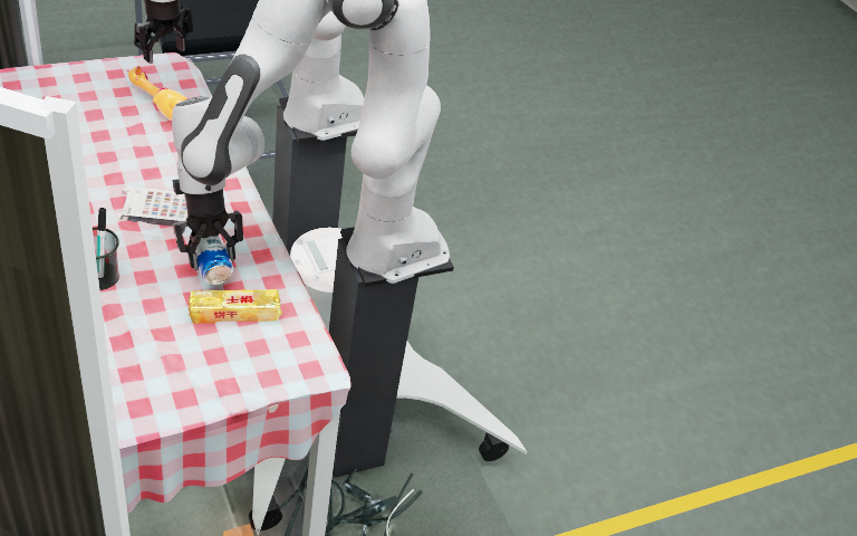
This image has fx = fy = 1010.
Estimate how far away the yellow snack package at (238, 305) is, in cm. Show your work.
True span ≈ 17.7 cm
Edge pixels: (188, 307), (281, 305)
Span in pixels = √((281 − 188)² + (307 − 305)²) = 93 px
Depth = focal length × true span ÷ span in pixels = 1010 × 17.7 ÷ 93 = 192.2 cm
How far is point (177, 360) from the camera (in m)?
1.891
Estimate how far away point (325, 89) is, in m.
2.389
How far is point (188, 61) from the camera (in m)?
2.603
